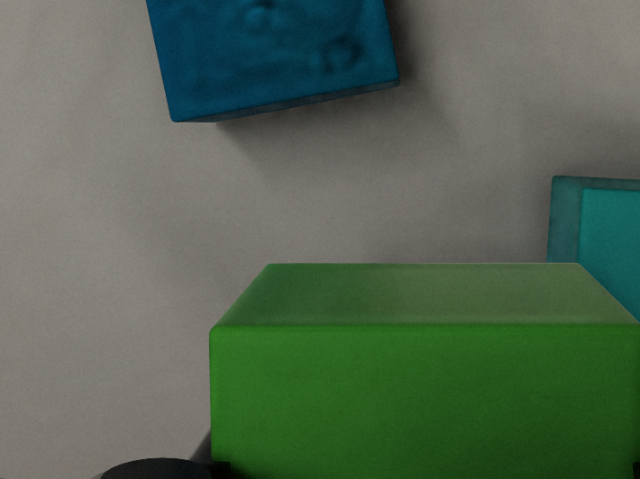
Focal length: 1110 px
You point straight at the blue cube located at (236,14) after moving 41 mm to the left and 75 mm up.
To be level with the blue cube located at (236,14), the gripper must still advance 84 mm.
